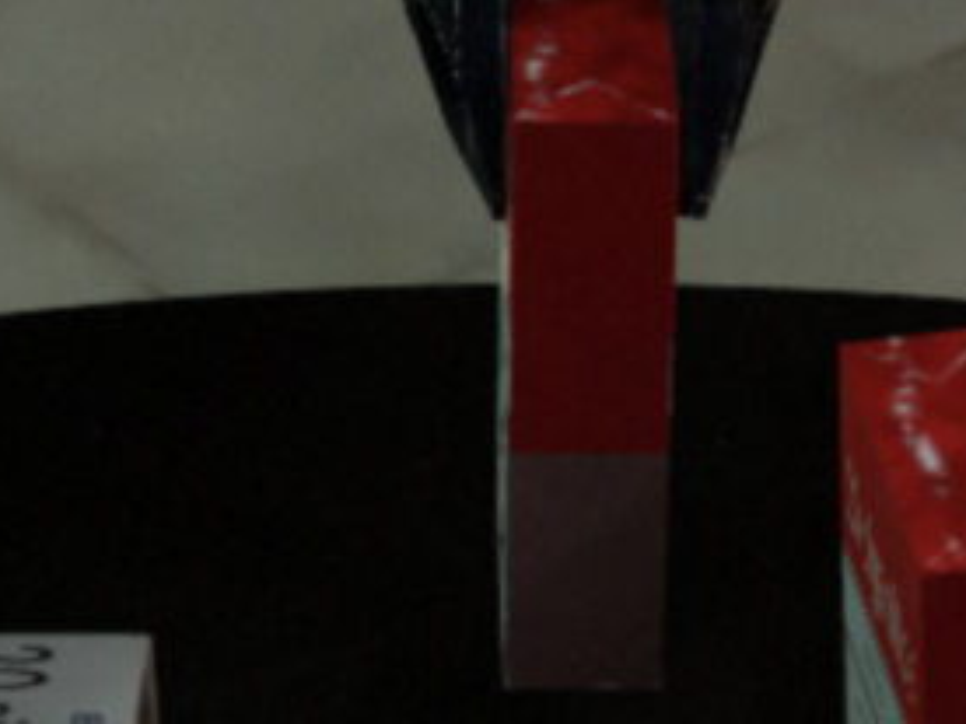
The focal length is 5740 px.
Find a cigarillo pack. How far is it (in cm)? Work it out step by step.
Location: (600, 631)
Endpoints: (501, 316), (671, 321)
Span in the image = sqrt((671 - 501)**2 + (321 - 316)**2) = 170 px
Physical span ~ 2.4 cm
Distance = focal length * physical span / span in the image = 5740 * 2.4 / 170 = 81.0 cm
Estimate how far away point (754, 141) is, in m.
2.39
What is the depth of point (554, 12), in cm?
81.2
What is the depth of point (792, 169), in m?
2.37
